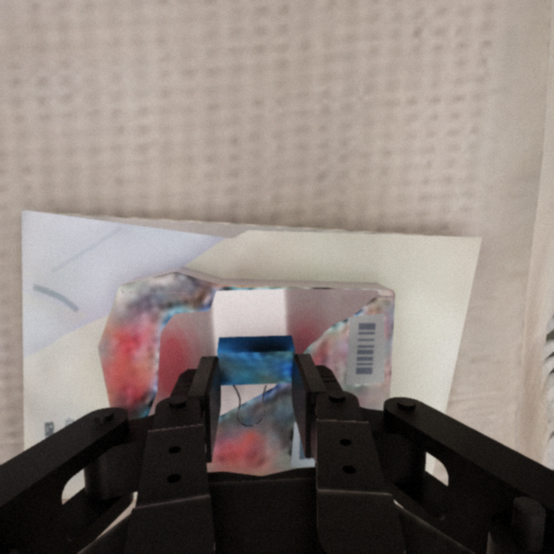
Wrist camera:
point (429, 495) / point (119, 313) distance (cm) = 12
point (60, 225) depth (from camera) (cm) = 17
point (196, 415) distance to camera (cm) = 10
